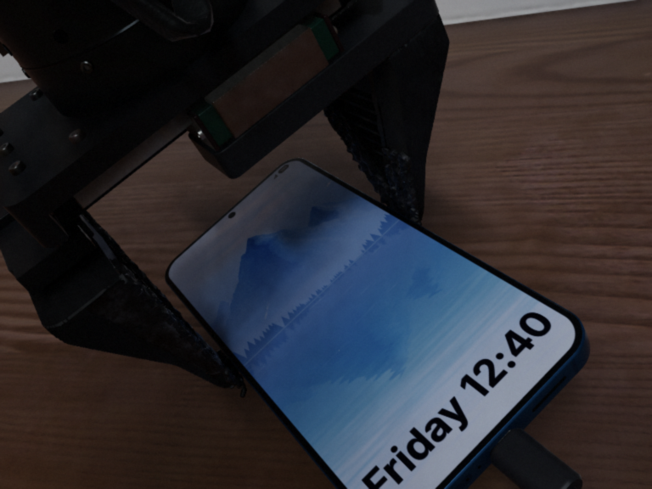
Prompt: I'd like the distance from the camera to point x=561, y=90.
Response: ~42.0 cm

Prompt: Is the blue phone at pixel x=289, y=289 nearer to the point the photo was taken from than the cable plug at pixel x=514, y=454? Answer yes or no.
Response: No

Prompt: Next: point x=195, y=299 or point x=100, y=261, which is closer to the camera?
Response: Point x=100, y=261

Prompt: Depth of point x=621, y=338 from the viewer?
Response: ~25.4 cm

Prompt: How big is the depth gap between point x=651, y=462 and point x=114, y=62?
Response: ~6.0 cm

